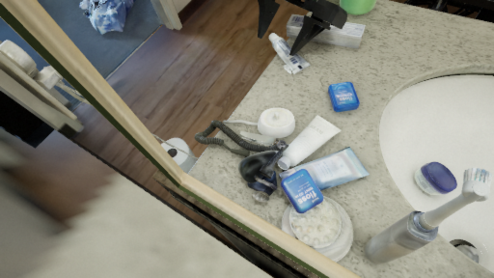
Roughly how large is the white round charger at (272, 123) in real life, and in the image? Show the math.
Physical size ≈ 5.9 cm
Opposite edges: (257, 123), (295, 123)
Size in the image = 295 − 257 = 38 px
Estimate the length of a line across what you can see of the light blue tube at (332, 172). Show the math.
Physical size ≈ 4.7 cm
Opposite edges: (326, 156), (337, 185)
Size in the image = √((337 − 326)² + (185 − 156)²) = 31 px
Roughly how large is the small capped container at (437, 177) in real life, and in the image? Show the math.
Physical size ≈ 5.8 cm
Opposite edges: (424, 191), (447, 168)
Size in the image = √((447 − 424)² + (191 − 168)²) = 33 px
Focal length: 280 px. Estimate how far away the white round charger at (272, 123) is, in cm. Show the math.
Depth = focal length × physical size ÷ size in the image = 280 × 5.9 ÷ 38 = 43.5 cm
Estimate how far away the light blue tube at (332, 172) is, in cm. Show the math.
Depth = focal length × physical size ÷ size in the image = 280 × 4.7 ÷ 31 = 42.5 cm
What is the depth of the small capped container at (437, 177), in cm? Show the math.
Depth = focal length × physical size ÷ size in the image = 280 × 5.8 ÷ 33 = 49.2 cm
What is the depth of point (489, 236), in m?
0.467
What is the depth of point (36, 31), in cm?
12.2
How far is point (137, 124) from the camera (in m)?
0.205
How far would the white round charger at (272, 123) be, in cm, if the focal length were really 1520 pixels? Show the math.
Depth = focal length × physical size ÷ size in the image = 1520 × 5.9 ÷ 38 = 236.0 cm
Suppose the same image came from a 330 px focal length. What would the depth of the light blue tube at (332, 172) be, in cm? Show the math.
Depth = focal length × physical size ÷ size in the image = 330 × 4.7 ÷ 31 = 50.0 cm
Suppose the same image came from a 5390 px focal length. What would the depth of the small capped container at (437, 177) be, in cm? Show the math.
Depth = focal length × physical size ÷ size in the image = 5390 × 5.8 ÷ 33 = 947.3 cm
